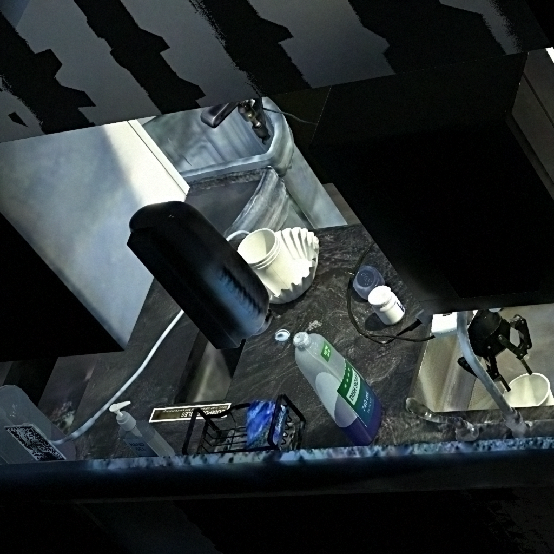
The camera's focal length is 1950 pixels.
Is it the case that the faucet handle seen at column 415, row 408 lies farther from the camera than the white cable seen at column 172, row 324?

no

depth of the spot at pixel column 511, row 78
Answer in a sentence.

Seen from the camera, the spot at pixel column 511, row 78 lies at a depth of 259 cm.

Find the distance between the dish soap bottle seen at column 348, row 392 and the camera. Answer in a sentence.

The range from the camera to the dish soap bottle seen at column 348, row 392 is 338 cm.

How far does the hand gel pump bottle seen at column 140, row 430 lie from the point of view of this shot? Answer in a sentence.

The hand gel pump bottle seen at column 140, row 430 sits 362 cm from the camera.

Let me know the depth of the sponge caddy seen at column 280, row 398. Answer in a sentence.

The range from the camera to the sponge caddy seen at column 280, row 398 is 351 cm.

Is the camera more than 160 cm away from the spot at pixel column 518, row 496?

yes

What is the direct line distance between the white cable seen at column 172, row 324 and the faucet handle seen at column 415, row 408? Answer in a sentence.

The Euclidean distance from the white cable seen at column 172, row 324 to the faucet handle seen at column 415, row 408 measures 72 cm.

